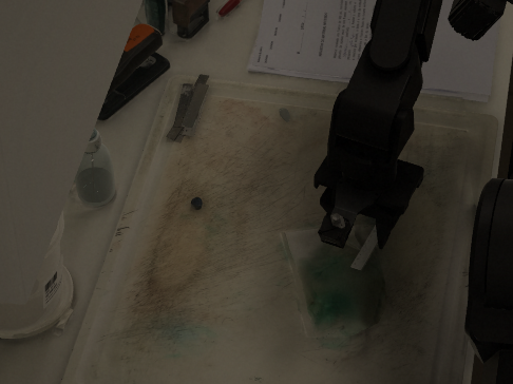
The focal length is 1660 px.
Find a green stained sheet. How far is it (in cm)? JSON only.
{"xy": [363, 298], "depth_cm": 178.6}
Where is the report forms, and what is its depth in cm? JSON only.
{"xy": [317, 77], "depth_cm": 204.8}
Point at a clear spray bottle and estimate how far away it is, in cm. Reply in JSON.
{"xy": [96, 162], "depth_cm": 184.1}
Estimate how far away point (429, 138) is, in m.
1.968
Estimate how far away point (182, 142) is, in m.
1.951
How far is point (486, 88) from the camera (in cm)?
203.9
